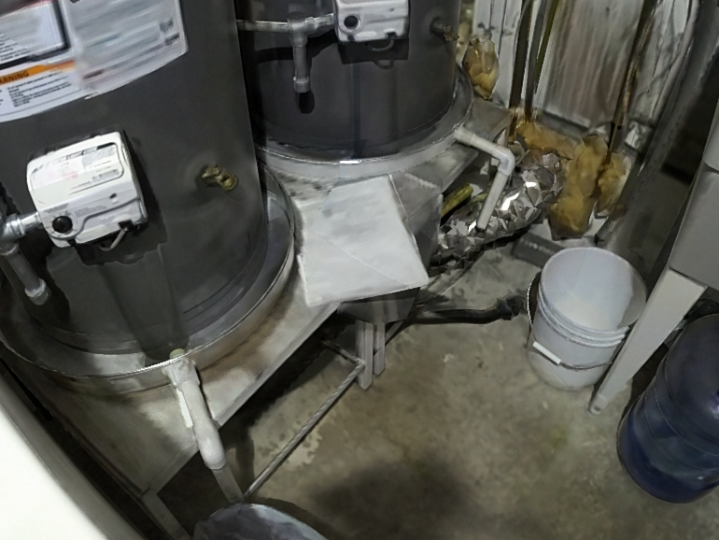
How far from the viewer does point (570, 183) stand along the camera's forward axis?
139.5cm

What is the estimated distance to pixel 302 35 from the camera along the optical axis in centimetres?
94.8

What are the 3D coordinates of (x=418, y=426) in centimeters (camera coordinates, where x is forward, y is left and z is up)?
(131.6, -13.0, -34.3)

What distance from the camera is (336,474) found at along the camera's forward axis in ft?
4.07

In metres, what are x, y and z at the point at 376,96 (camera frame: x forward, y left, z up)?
(1.156, -0.033, 0.335)

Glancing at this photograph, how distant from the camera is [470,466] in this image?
4.090 ft

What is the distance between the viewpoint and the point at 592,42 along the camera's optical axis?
121.4cm

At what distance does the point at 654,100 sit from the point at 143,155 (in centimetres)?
103.8

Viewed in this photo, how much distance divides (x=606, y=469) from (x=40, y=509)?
1.22 meters

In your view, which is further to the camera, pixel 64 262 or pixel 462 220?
pixel 462 220

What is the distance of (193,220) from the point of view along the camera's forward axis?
83.4 cm

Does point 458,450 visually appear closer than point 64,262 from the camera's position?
No

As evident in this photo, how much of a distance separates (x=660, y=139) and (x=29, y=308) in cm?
127.8

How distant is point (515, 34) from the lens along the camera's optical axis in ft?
4.32

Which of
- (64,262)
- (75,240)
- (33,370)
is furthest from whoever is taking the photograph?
(33,370)

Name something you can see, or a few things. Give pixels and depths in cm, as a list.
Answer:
- white bucket (585, 281): 139.0 cm

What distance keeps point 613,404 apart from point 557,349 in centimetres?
22.6

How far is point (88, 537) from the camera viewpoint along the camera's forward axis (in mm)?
303
